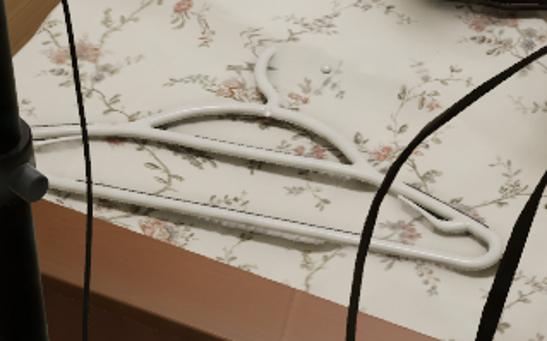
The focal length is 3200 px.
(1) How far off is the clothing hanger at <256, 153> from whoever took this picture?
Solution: Approximately 2.43 metres.
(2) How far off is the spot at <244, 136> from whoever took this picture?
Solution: Approximately 2.46 metres.
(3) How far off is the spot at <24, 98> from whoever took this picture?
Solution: Approximately 2.50 metres.
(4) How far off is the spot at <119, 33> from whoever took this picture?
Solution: Approximately 2.56 metres.
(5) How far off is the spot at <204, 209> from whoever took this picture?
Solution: Approximately 2.38 metres.
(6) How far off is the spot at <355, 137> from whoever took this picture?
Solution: Approximately 2.46 metres.
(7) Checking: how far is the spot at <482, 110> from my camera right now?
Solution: About 2.47 metres from the camera.
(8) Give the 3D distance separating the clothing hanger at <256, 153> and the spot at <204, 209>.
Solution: The distance is about 0.08 metres.
